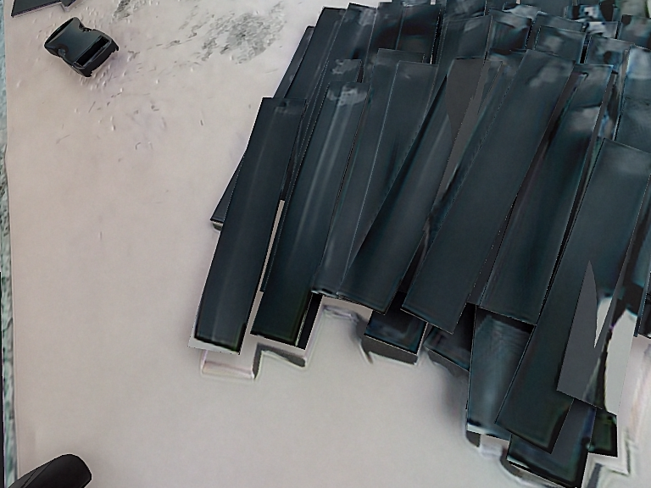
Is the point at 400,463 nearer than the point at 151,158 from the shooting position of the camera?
Yes

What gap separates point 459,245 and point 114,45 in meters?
0.233

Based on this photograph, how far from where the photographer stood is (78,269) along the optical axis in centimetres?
20.3

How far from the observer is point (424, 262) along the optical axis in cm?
15.3

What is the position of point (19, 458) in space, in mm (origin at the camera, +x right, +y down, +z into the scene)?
(-126, 89, 173)

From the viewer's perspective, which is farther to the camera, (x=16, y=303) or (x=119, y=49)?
(x=119, y=49)

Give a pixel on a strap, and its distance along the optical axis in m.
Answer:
(597, 220), 0.146 m

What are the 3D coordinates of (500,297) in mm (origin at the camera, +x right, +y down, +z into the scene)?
(61, 19, 145)

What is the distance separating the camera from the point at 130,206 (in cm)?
21.1

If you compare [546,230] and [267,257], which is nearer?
[546,230]

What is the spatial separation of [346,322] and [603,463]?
0.315ft

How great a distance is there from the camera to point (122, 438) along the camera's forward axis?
6.62 inches

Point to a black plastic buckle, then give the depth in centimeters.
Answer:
(92, 45), 25.0 centimeters

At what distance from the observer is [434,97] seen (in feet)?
0.616

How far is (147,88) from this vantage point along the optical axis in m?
0.240

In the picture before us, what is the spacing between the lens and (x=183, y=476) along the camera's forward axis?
0.158 m

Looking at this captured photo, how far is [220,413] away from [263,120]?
13.3 cm

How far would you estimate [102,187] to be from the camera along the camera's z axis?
0.720 ft

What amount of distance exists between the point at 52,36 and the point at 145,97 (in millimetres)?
84
